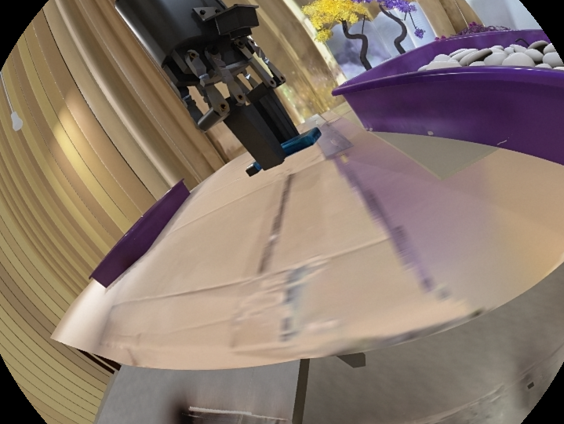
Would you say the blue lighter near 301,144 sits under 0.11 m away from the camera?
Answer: no
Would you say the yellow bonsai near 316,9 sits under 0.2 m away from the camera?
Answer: no
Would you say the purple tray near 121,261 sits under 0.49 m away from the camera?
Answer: yes
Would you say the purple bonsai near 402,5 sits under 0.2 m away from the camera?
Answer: no
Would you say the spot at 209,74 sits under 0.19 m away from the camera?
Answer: yes
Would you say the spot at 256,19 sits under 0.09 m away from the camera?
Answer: no
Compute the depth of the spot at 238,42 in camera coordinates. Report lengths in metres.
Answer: around 0.145 m
